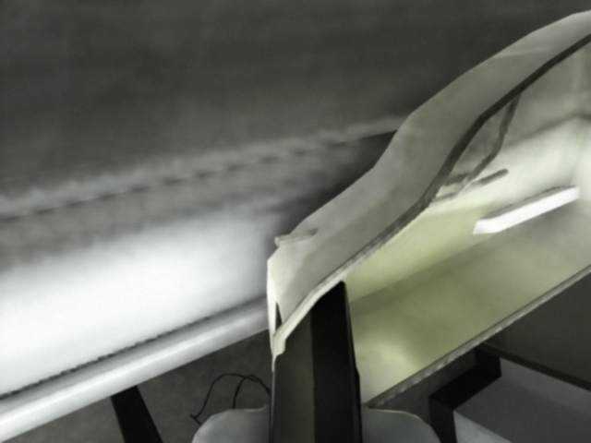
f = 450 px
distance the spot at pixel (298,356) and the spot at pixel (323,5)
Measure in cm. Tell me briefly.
Somewhere around 7.9cm.
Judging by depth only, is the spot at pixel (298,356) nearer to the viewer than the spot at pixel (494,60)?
yep
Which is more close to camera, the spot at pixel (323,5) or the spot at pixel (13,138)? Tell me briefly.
The spot at pixel (13,138) is closest.
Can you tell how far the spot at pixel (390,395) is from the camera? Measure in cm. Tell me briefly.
10.3cm.
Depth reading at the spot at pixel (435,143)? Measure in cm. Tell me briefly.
9.2cm, roughly.
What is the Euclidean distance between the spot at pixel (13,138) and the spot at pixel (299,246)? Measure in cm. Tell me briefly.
About 5.5cm, straight-line.
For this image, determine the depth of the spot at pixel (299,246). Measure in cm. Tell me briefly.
Depth: 9.2cm.
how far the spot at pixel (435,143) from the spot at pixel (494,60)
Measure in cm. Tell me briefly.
Looks like 3.5cm.
